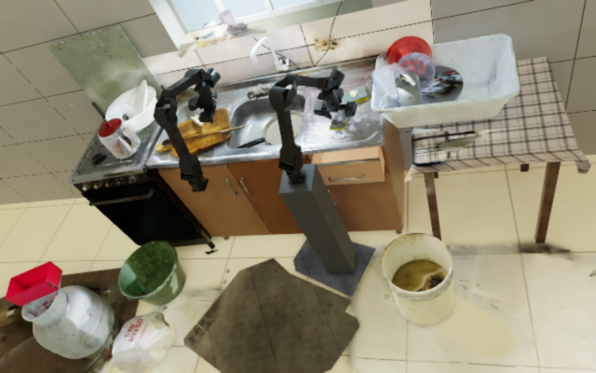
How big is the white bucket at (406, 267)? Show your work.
Physical span ≈ 44.2 cm
Edges: (415, 233), (418, 325)
Apparent span = √((418 - 415)² + (325 - 233)²) = 92 px
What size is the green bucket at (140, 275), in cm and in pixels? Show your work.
Physical span ≈ 37.2 cm
Edges: (145, 302), (161, 240)
Apparent span = √((161 - 145)² + (302 - 240)²) = 64 px
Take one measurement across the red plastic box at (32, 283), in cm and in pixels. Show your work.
Physical span ≈ 16.4 cm
Edges: (27, 271), (39, 298)
Apparent span = √((39 - 27)² + (298 - 271)²) = 30 px
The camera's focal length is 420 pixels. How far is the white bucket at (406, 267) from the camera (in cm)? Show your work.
Distance = focal length × physical span / apparent span = 420 × 44.2 / 92 = 201.8 cm
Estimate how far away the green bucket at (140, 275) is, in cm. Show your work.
Distance = focal length × physical span / apparent span = 420 × 37.2 / 64 = 244.1 cm
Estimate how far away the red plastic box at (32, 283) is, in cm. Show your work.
Distance = focal length × physical span / apparent span = 420 × 16.4 / 30 = 229.6 cm
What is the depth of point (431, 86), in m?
1.777
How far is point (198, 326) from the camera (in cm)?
235.0
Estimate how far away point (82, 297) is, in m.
2.304
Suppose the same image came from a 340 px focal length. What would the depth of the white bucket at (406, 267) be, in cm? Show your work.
Distance = focal length × physical span / apparent span = 340 × 44.2 / 92 = 163.3 cm
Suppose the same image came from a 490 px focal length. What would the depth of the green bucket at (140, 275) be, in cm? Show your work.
Distance = focal length × physical span / apparent span = 490 × 37.2 / 64 = 284.8 cm
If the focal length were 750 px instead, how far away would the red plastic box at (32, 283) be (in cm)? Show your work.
Distance = focal length × physical span / apparent span = 750 × 16.4 / 30 = 410.0 cm
